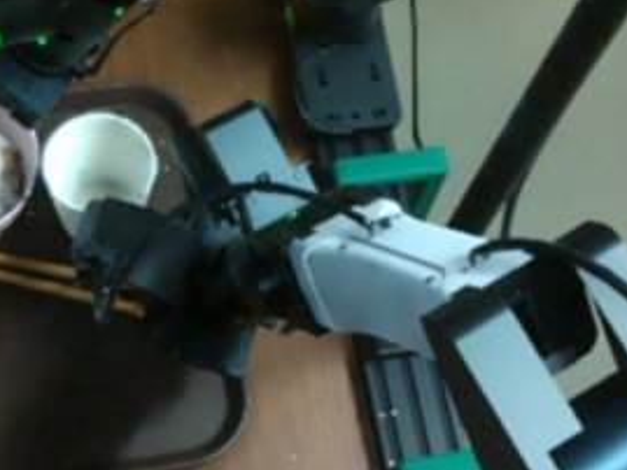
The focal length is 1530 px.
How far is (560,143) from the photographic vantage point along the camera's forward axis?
6.755 feet

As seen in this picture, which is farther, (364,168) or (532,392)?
(364,168)

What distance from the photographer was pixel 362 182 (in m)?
1.120

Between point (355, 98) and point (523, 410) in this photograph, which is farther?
point (355, 98)

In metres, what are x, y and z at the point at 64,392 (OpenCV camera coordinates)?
(-0.174, 0.110, 1.060)

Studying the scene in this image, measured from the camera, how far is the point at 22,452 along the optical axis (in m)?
1.039

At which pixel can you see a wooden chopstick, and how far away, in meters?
[73, 294], 1.081 meters

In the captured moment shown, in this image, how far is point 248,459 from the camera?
1061mm

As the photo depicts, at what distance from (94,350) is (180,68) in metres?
0.237

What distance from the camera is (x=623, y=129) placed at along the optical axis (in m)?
2.079

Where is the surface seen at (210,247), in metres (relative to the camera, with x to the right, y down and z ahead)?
(-0.066, 0.008, 0.982)

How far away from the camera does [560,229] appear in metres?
2.009

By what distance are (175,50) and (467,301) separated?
58.7 cm

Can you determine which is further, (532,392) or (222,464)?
(222,464)

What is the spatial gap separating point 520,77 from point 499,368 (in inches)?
58.98

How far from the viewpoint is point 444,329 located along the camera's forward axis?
63.2 centimetres

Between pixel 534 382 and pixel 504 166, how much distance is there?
220 mm

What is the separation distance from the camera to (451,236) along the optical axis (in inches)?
29.01
